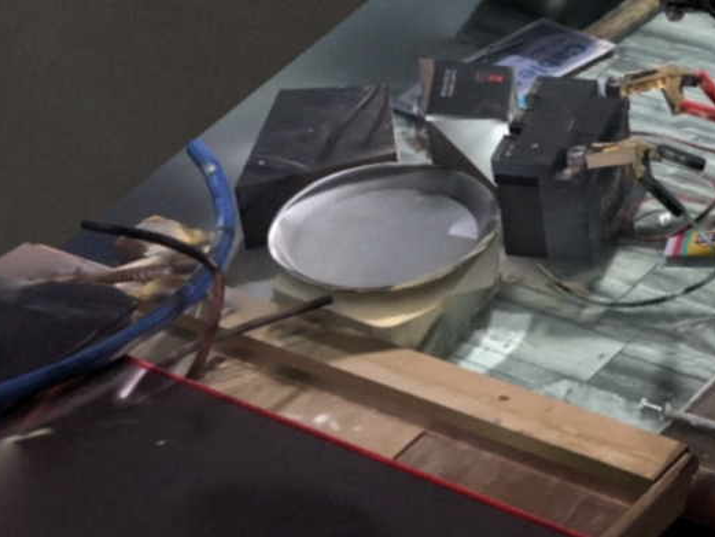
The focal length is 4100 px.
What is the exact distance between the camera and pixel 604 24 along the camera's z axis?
3179mm

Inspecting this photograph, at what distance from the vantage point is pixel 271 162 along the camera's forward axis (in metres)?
2.97

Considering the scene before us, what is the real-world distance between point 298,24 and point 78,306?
1.18 m

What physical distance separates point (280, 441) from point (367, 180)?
314 millimetres

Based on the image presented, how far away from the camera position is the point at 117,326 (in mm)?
2841

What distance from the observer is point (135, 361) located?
279.7cm

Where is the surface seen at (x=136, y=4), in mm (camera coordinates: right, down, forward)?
(-208, -248, 3860)

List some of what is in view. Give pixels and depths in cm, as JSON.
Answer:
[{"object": "red-handled clamp", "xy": [634, 80], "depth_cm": 293.9}, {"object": "black box", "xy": [299, 153], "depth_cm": 297.5}, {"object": "blue hose", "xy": [58, 370], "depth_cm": 277.0}, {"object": "black battery", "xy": [542, 205], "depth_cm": 290.5}, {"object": "round steel tray", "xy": [422, 236], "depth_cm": 290.1}]

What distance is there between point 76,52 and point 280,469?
4.014 ft

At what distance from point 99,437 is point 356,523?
0.687 ft

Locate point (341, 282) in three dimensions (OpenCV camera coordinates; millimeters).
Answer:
(-12, 10, 2866)

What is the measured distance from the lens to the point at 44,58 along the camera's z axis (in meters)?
3.82

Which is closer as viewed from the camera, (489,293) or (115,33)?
(489,293)

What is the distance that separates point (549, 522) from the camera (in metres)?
2.60

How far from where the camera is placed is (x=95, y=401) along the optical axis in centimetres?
276.6

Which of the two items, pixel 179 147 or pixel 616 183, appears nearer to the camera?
pixel 616 183

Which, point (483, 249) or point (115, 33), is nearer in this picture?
point (483, 249)

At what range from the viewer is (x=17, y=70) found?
3804mm
